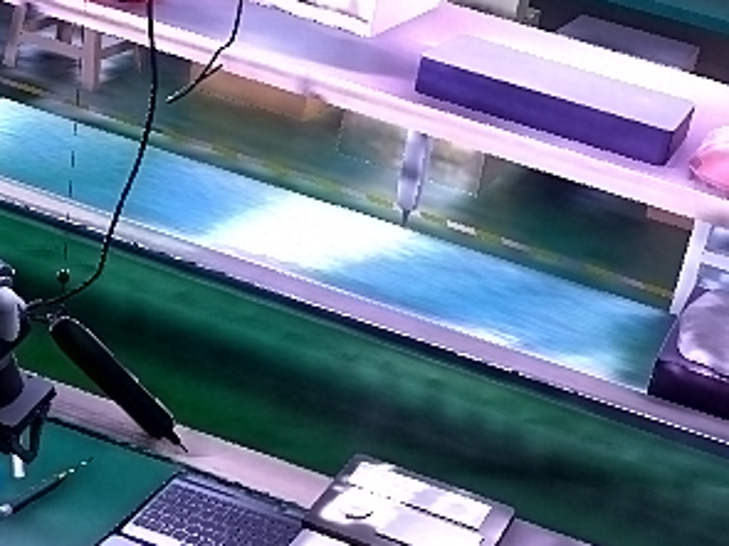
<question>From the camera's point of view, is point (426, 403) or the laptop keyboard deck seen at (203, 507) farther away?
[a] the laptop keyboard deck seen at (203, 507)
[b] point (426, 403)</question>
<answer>[b] point (426, 403)</answer>
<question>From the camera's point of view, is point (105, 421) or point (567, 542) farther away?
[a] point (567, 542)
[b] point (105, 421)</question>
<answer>[b] point (105, 421)</answer>
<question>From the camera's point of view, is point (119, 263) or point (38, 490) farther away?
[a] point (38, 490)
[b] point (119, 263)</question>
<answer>[b] point (119, 263)</answer>
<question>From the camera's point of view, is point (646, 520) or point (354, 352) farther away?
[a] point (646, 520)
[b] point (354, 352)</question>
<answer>[b] point (354, 352)</answer>
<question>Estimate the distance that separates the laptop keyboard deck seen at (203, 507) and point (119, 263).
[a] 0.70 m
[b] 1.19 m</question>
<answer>[a] 0.70 m</answer>
